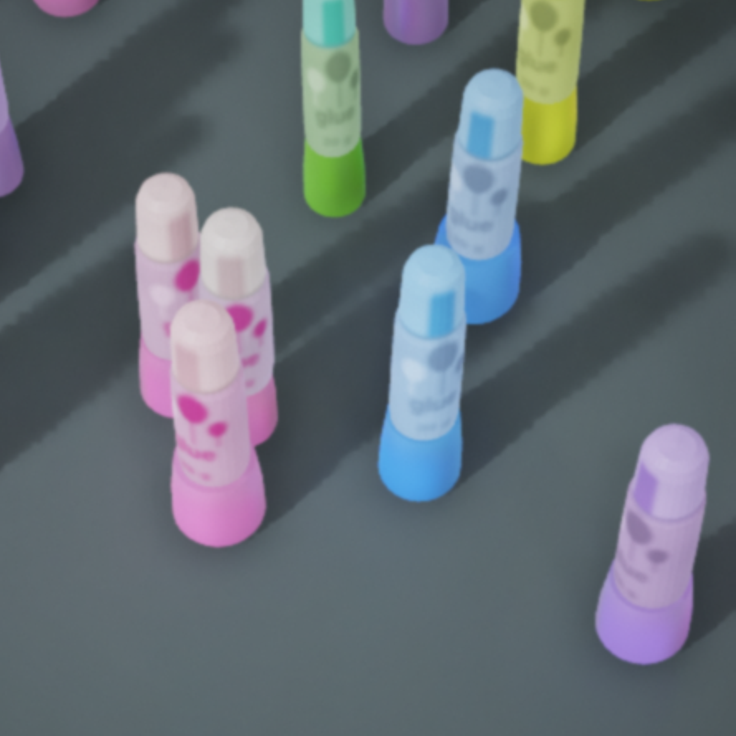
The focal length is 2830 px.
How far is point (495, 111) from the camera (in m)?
0.597
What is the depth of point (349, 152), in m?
0.658
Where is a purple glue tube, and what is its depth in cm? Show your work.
Pixel: (642, 563)
Opposite edges: (611, 565), (692, 581)
Apparent size = √((692 − 611)² + (581 − 565)²) = 83 px
True size ≈ 1.7 cm
Distance = focal length × true size ÷ apparent size = 2830 × 1.7 ÷ 83 = 58.0 cm
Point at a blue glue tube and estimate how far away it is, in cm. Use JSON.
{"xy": [478, 227], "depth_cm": 62.7}
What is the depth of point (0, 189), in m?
0.677
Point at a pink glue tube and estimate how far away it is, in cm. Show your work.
Pixel: (229, 457)
Opposite edges: (173, 457), (254, 449)
Apparent size = √((254 − 173)² + (457 − 449)²) = 81 px
True size ≈ 1.7 cm
Distance = focal length × true size ÷ apparent size = 2830 × 1.7 ÷ 81 = 59.4 cm
